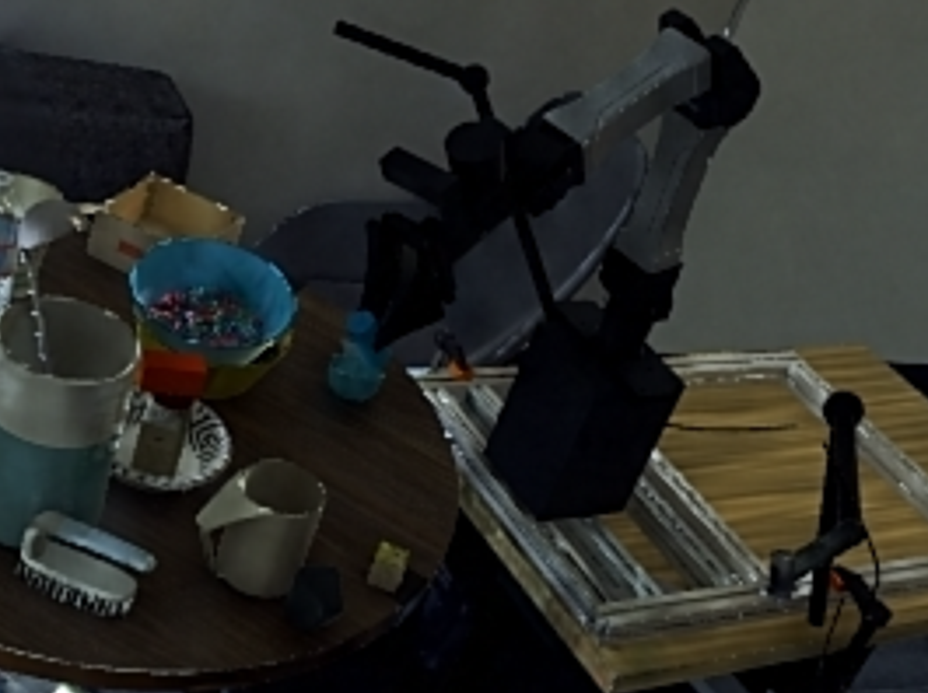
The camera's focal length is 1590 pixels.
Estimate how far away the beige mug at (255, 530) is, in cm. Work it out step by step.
Real size ≈ 12.2 cm
Opposite edges: (227, 580), (294, 464)
Size in the image = √((294 − 227)² + (580 − 464)²) = 134 px
Depth = focal length × real size ÷ size in the image = 1590 × 12.2 ÷ 134 = 144.8 cm
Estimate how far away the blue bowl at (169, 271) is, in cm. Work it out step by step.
Real size ≈ 17.4 cm
Opposite edges: (133, 273), (289, 325)
Size in the image = √((289 − 133)² + (325 − 273)²) = 164 px
Depth = focal length × real size ÷ size in the image = 1590 × 17.4 ÷ 164 = 168.7 cm
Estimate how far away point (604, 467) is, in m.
2.003
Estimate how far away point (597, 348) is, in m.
1.957
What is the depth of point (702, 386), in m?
2.478
